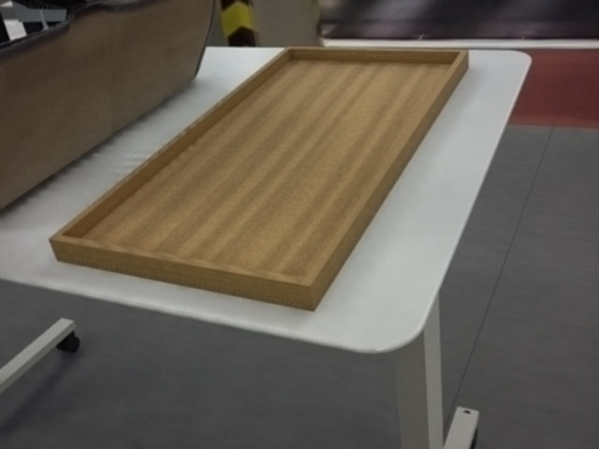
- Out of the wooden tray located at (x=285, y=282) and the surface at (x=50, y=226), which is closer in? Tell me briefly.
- The wooden tray located at (x=285, y=282).
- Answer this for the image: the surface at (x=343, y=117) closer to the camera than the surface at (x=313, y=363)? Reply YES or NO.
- YES.
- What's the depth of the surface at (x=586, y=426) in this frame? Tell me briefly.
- Approximately 1337 mm.
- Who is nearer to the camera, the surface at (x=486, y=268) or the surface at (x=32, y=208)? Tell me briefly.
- The surface at (x=32, y=208).
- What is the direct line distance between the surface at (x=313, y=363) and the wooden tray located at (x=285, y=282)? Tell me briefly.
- The distance is about 1117 mm.
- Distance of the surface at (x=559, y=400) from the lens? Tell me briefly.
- It's roughly 1399 mm from the lens.
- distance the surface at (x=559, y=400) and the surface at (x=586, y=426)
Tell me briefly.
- The distance is about 76 mm.
